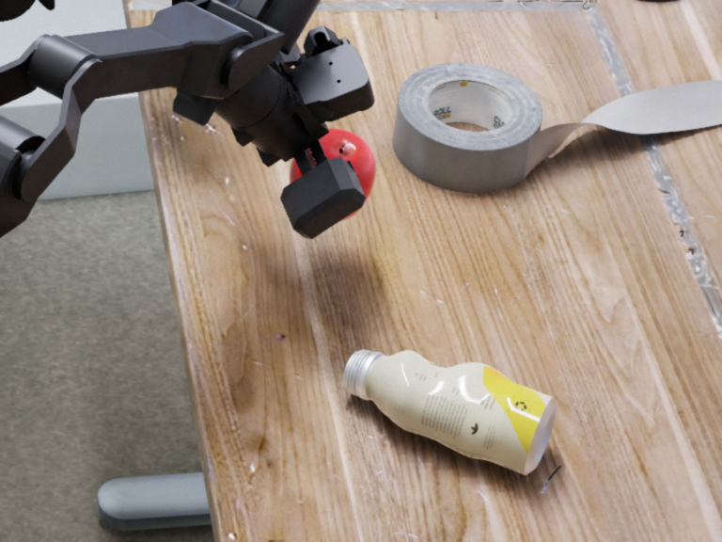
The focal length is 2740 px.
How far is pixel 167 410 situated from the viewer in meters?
3.492

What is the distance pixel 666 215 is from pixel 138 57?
2.168 feet

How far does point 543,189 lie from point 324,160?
32.8 centimetres

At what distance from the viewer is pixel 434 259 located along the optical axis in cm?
240.4

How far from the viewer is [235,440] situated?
2.201 meters

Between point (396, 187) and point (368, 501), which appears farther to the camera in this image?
point (396, 187)

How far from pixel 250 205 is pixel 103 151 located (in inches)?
53.29

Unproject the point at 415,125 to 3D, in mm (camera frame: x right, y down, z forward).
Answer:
(49, -131, 2467)

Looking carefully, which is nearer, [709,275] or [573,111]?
[709,275]

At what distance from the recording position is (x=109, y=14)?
385.1 cm

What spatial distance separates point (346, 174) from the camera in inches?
87.07

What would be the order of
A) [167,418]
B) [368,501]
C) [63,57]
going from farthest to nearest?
[167,418] → [368,501] → [63,57]

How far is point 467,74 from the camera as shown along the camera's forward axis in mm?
2536

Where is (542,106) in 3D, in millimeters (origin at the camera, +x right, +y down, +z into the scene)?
(172, -155, 2596)

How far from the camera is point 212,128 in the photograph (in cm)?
251.5

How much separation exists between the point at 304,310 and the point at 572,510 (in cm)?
30.6

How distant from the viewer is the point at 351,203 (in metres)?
2.209
